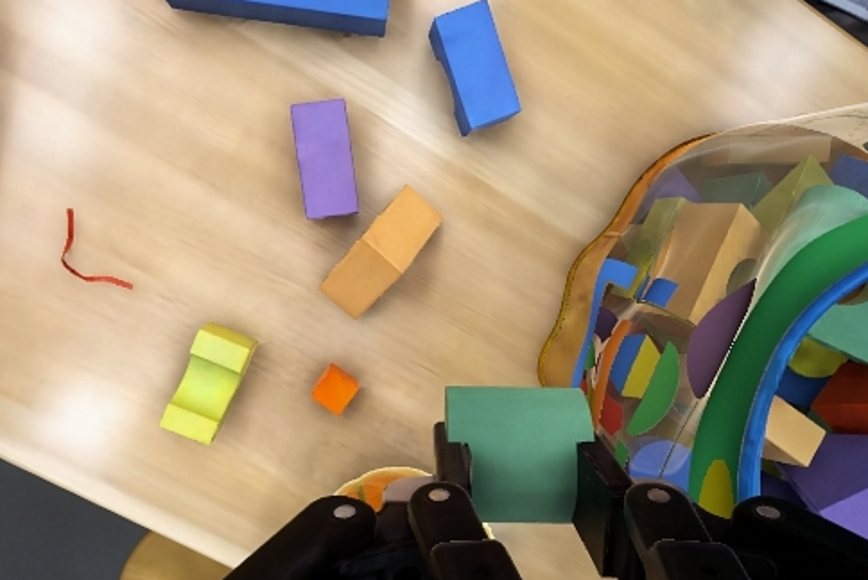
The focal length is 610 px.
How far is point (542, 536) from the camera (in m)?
0.51
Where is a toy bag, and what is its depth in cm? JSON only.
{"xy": [718, 336], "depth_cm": 28.9}
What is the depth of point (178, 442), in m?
0.47
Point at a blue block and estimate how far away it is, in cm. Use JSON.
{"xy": [467, 51], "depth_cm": 40.5}
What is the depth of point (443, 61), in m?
0.42
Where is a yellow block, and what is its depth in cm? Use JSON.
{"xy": [187, 415], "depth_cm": 42.8}
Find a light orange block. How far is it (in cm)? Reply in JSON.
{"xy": [406, 219], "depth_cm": 43.3}
